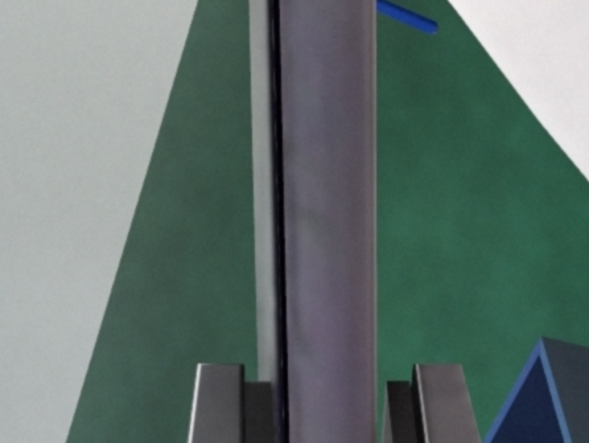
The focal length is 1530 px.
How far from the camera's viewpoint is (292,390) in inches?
4.77

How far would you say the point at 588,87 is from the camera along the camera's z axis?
50.4 cm

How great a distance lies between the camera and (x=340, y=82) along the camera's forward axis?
0.123 metres

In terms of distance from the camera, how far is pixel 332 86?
123 mm

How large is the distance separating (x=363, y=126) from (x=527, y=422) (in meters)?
1.306

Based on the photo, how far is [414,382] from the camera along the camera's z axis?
0.437ft

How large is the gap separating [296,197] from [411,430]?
2.2 cm

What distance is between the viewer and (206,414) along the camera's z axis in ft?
0.420

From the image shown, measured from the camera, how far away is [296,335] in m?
0.121

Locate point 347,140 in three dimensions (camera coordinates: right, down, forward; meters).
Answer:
(0.004, -0.006, 0.123)

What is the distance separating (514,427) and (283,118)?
51.56 inches

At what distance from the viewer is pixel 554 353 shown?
4.409 ft

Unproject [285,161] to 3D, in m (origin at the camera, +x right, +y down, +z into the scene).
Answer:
(-0.001, -0.005, 0.124)

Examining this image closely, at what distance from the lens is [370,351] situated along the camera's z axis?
0.409 feet

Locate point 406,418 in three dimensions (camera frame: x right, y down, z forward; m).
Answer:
(0.009, 0.016, 0.128)
